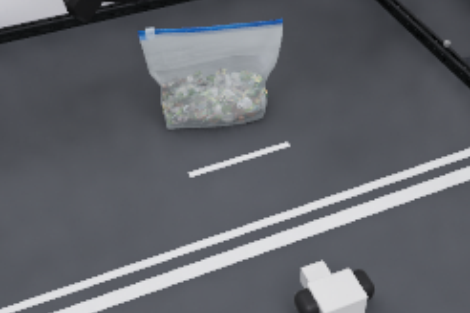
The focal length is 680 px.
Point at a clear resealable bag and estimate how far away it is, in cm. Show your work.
Position in the image: (214, 62)
Endpoints: (155, 78), (271, 71)
Size in the image = √((271 - 155)² + (78 - 71)²) = 116 px
Actual size ≈ 16.1 cm
Depth = focal length · actual size / size in the image = 680 · 16.1 / 116 = 94.4 cm
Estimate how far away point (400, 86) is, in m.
1.05
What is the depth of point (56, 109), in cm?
102.6
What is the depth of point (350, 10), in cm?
122.1
